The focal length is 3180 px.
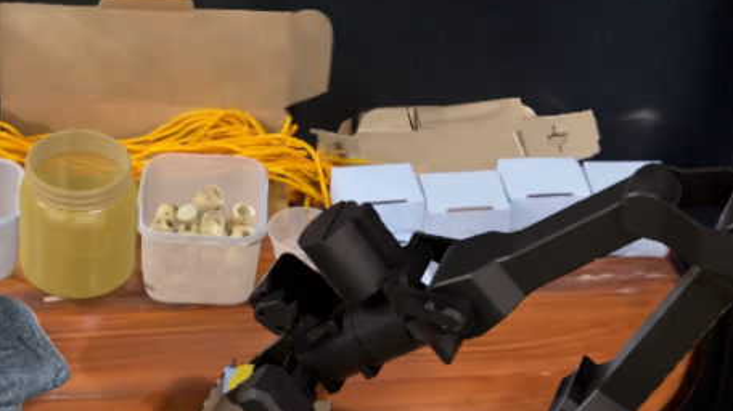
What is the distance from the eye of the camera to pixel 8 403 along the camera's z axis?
2669mm

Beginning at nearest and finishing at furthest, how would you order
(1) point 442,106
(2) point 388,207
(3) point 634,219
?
(3) point 634,219, (2) point 388,207, (1) point 442,106

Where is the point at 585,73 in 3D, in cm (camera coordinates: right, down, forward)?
(21.2, -12.8, 307.0)

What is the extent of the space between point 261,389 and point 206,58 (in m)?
0.490

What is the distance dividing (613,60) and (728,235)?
29.85 inches

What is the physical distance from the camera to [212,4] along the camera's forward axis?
2.969m

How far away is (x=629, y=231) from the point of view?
2.373m

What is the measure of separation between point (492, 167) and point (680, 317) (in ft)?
1.844

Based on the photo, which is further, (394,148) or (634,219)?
(394,148)

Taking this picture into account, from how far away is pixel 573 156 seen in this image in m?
2.957

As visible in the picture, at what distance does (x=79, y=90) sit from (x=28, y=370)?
0.335 m

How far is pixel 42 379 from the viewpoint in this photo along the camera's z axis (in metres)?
2.701

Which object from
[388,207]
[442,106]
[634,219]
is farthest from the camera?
[442,106]

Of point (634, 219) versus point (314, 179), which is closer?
point (634, 219)

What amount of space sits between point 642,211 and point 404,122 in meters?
0.657

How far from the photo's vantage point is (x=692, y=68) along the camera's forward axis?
121.99 inches

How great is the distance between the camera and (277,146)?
2.891 meters

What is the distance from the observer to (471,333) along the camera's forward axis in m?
2.473

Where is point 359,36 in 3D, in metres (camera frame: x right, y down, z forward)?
(-0.007, -0.160, 3.001)

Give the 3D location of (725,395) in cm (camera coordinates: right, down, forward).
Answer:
(37.0, 19.6, 327.4)

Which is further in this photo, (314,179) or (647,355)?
(314,179)

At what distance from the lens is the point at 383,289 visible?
2.467 meters

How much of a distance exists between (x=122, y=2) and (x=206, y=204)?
0.202m
